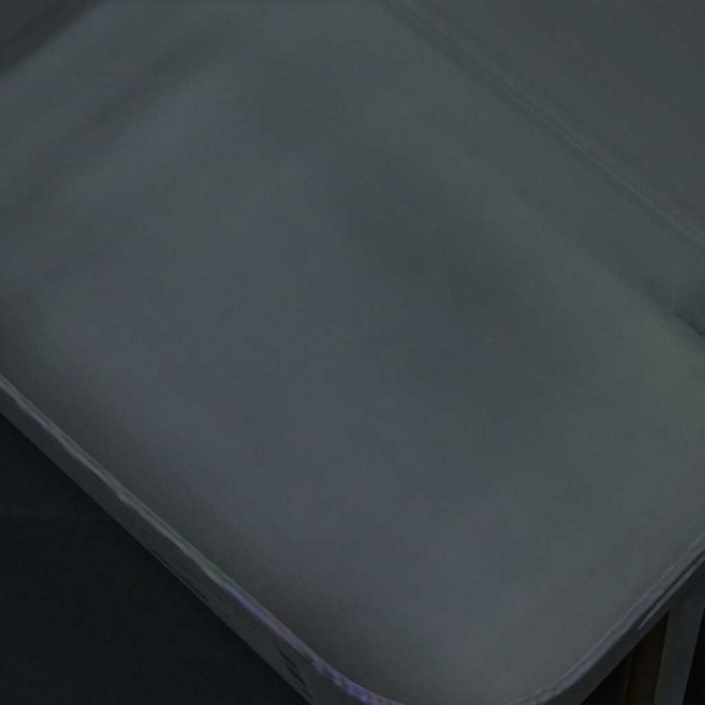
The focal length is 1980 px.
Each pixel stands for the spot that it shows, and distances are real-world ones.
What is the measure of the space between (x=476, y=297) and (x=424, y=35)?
0.09 metres

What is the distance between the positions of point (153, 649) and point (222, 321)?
98mm

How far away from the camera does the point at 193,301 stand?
1.846 ft

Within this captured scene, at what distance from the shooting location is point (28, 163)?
1.918 feet

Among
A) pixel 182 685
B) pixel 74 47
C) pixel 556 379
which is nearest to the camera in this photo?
pixel 182 685

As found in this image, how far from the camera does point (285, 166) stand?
1.915ft

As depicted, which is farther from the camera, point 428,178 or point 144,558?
point 428,178

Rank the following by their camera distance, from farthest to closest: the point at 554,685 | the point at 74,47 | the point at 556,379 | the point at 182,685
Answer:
the point at 74,47, the point at 556,379, the point at 182,685, the point at 554,685

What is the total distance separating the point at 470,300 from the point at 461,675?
0.364ft

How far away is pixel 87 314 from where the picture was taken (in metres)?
0.56

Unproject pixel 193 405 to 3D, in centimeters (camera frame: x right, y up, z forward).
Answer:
(-4.4, -1.5, 54.7)

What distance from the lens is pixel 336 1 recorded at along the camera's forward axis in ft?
2.01

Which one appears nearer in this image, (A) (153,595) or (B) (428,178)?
(A) (153,595)

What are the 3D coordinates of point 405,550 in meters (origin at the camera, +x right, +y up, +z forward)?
(0.014, -0.053, 0.527)

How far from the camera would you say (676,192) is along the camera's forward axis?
569 mm

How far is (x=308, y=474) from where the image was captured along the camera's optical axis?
0.54m

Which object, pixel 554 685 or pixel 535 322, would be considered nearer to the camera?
pixel 554 685

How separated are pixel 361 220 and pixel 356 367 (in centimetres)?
4.8

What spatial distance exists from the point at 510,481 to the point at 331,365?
0.06 m

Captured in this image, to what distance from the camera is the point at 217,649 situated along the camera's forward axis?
517mm

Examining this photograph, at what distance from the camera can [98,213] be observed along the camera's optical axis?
576mm

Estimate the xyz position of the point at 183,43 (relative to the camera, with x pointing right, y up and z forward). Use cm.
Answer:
(-5.2, 9.5, 60.4)

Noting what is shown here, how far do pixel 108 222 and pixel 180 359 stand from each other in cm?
5.1
